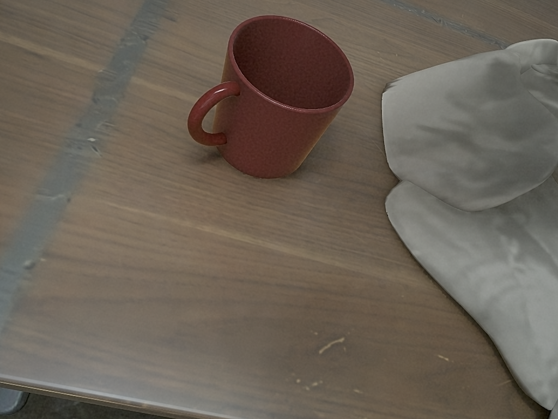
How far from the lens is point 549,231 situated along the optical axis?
0.330 metres

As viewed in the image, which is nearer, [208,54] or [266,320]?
[266,320]

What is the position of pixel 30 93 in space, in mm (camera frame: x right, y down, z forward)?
(-172, -80, 299)

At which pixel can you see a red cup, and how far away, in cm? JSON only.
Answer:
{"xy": [283, 66], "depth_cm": 32.7}

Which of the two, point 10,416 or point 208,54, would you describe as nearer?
point 208,54

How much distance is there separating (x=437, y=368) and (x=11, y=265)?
27.2 centimetres

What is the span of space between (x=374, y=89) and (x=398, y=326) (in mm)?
230

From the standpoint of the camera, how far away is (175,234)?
0.281 metres

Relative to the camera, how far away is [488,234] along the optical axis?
12.90 inches

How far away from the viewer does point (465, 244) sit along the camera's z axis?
324 millimetres

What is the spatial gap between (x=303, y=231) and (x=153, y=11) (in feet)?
0.771

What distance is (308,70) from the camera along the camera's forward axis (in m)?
0.322

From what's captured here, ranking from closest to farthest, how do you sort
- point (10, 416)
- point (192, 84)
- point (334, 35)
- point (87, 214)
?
1. point (87, 214)
2. point (192, 84)
3. point (334, 35)
4. point (10, 416)

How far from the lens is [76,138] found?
293 mm

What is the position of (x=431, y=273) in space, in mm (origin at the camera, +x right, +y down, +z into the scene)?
(114, 47, 323)

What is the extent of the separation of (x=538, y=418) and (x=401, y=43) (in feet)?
1.215

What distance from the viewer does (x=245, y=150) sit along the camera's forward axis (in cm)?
29.8

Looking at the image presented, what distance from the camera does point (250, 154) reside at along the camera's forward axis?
11.75 inches
